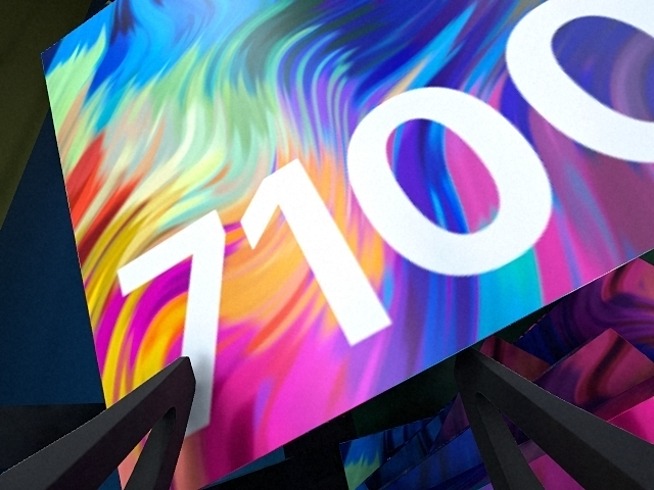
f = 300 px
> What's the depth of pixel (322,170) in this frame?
11.7 cm.
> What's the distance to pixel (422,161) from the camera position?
10.7 cm.
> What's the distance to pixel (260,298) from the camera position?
10.9 cm.
